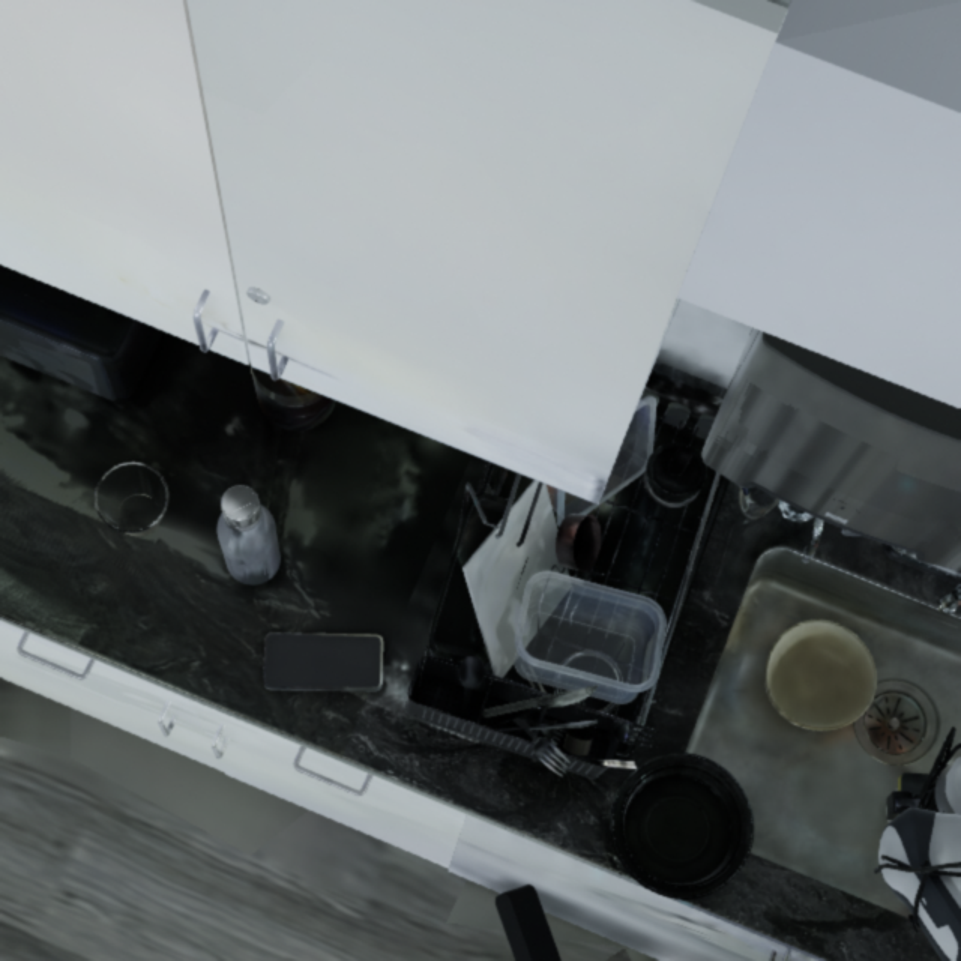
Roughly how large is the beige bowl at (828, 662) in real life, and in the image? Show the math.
True span ≈ 15.1 cm
Opposite edges: (820, 618), (820, 731)
Apparent span = 731 − 618 = 113 px
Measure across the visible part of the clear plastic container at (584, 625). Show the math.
True span ≈ 17.6 cm
Opposite edges: (518, 619), (660, 657)
Apparent span = √((660 − 518)² + (657 − 619)²) = 147 px
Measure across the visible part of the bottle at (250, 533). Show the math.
True span ≈ 6.9 cm
Opposite edges: (219, 539), (276, 530)
Apparent span = √((276 − 219)² + (539 − 530)²) = 58 px
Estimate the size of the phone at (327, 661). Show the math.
True span ≈ 15.0 cm
Opposite edges: (264, 661), (382, 661)
Apparent span = 382 − 264 = 118 px
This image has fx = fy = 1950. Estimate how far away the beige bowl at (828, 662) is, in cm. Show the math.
Distance from the camera = focal length × true span ÷ apparent span = 1950 × 15.1 ÷ 113 = 260.6 cm
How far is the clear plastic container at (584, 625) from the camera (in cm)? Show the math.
Distance from the camera = focal length × true span ÷ apparent span = 1950 × 17.6 ÷ 147 = 233.5 cm
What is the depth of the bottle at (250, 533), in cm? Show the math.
Distance from the camera = focal length × true span ÷ apparent span = 1950 × 6.9 ÷ 58 = 232.0 cm
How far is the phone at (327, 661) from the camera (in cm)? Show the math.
Distance from the camera = focal length × true span ÷ apparent span = 1950 × 15.0 ÷ 118 = 247.9 cm
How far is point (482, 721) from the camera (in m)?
2.401
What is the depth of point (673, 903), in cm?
256.7
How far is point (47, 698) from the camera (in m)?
3.308
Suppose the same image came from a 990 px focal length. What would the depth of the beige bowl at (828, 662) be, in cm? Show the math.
Distance from the camera = focal length × true span ÷ apparent span = 990 × 15.1 ÷ 113 = 132.3 cm
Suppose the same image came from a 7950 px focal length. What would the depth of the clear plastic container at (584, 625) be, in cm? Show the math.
Distance from the camera = focal length × true span ÷ apparent span = 7950 × 17.6 ÷ 147 = 951.8 cm
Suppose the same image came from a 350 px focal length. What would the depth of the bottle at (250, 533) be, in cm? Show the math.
Distance from the camera = focal length × true span ÷ apparent span = 350 × 6.9 ÷ 58 = 41.6 cm
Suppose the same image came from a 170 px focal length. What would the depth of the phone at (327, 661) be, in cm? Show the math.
Distance from the camera = focal length × true span ÷ apparent span = 170 × 15.0 ÷ 118 = 21.6 cm
